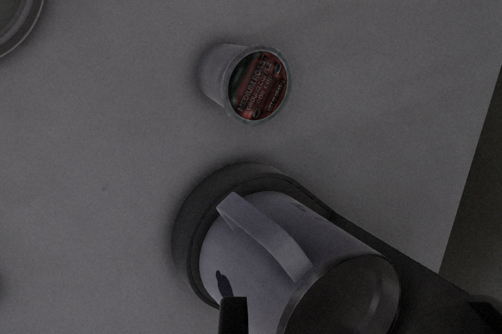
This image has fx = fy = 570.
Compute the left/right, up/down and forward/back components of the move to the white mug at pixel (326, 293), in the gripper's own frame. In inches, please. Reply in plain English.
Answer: The hand-frame displacement from the fingertips to the white mug at pixel (326, 293) is 1.1 inches to the right, 3.2 inches down and 8.2 inches forward.
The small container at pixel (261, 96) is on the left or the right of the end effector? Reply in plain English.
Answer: The side of the gripper that the small container at pixel (261, 96) is on is the left.
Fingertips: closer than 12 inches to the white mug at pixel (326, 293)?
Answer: yes
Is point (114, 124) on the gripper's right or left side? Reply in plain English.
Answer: To reach point (114, 124), the hand has to go left.
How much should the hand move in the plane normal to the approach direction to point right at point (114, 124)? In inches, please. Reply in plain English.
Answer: The in-plane displacement from the gripper axis to point (114, 124) amounts to 4.3 inches to the left and 1.4 inches up.
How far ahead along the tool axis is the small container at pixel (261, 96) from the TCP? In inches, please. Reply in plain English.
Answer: Looking down the gripper's axis, the fingertips are behind the small container at pixel (261, 96) by 7.5 inches.
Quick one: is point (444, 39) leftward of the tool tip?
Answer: no
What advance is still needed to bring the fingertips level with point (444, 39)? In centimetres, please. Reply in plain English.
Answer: Moving straight along its axis, the tool tip reaches the level of point (444, 39) after 32.8 centimetres.
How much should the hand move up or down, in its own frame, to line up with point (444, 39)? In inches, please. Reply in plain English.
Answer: The gripper's vertical error to point (444, 39), expressed in its own frame, is 3.5 inches up.
